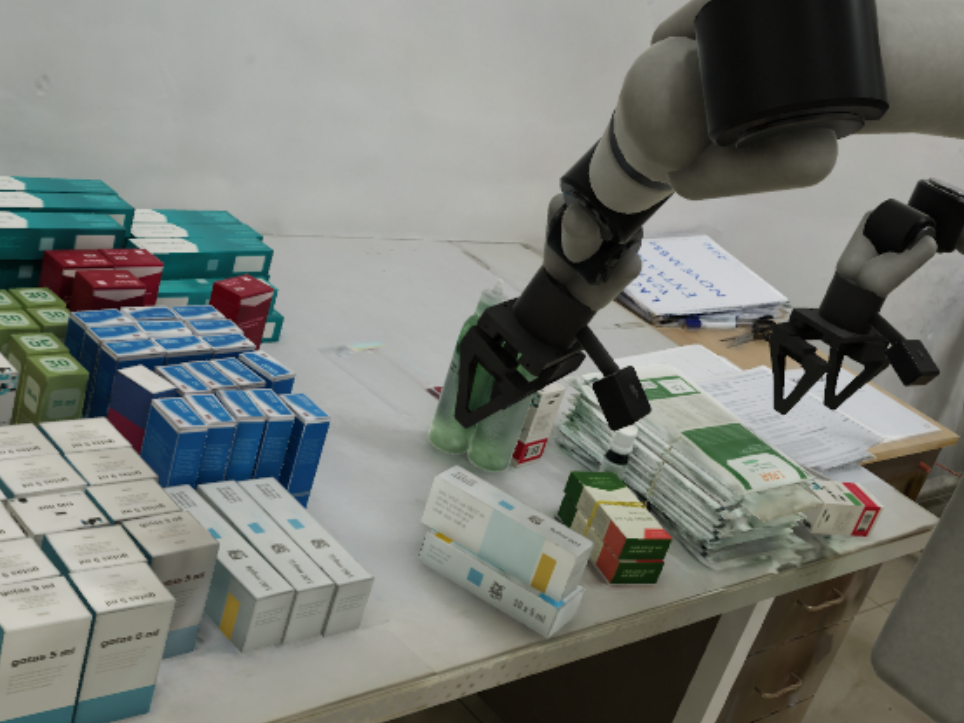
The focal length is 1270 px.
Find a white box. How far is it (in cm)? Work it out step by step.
Location: (136, 657)
Endpoints: (120, 564), (124, 719)
Size in pixels = √((124 − 120)² + (719 − 564)²) = 155 px
Physical size ≈ 10.0 cm
Depth = focal length × physical size ÷ size in pixels = 1270 × 10.0 ÷ 155 = 81.9 cm
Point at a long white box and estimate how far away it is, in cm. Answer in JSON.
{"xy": [302, 528], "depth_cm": 97.2}
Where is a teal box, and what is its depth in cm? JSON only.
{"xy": [53, 227], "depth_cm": 112.4}
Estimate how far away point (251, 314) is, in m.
1.206
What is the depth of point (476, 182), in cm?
184.7
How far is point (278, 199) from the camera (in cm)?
162.6
